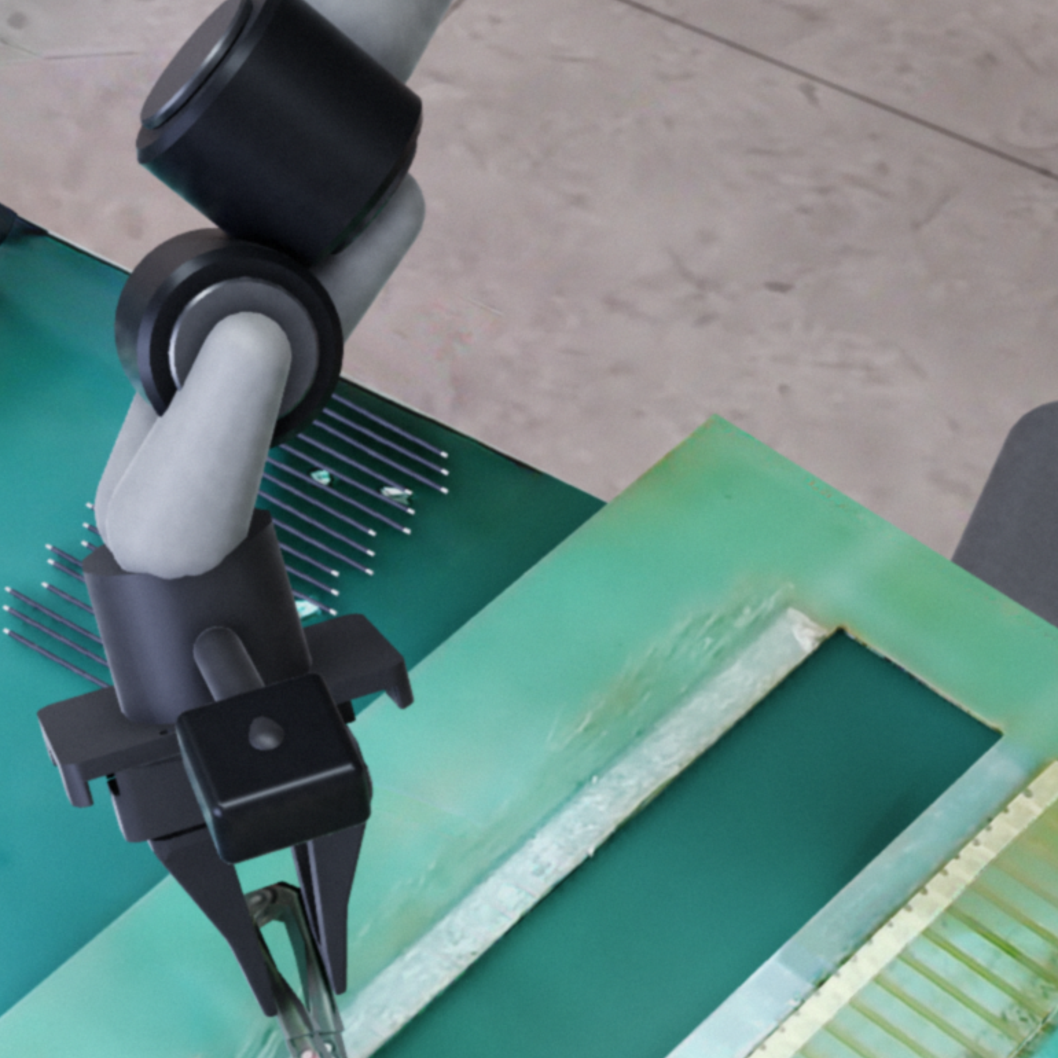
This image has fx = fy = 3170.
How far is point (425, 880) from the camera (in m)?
1.040
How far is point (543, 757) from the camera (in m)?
1.069
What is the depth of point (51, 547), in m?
1.139
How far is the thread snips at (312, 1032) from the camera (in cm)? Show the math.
Actual size ≈ 1.8 cm
Edge pixels: (284, 1041), (342, 1023)
Size in pixels = √((342 − 284)² + (1041 − 1023)²) = 61 px
Depth = focal length × actual size / size in pixels = 3170 × 1.8 / 61 = 93.5 cm
